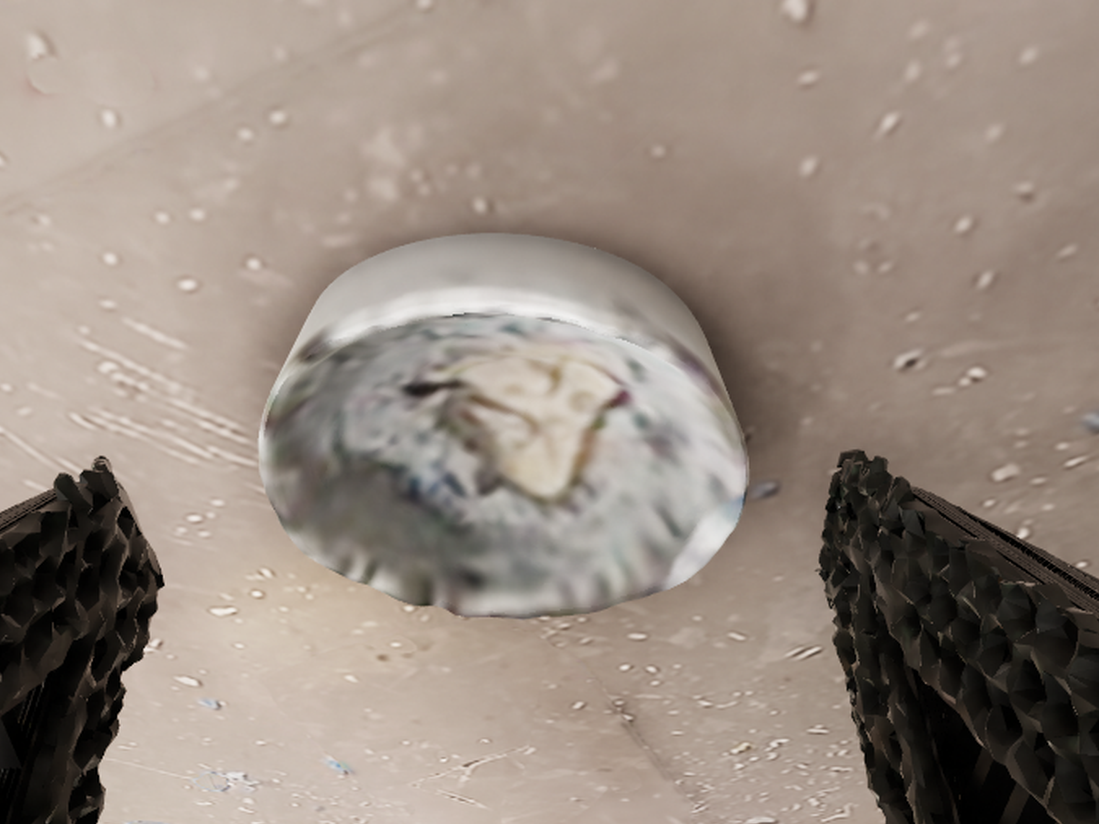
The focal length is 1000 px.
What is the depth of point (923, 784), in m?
0.083
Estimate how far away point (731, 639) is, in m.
0.149
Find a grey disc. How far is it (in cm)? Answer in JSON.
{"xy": [446, 399], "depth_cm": 11.2}
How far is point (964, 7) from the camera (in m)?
0.080
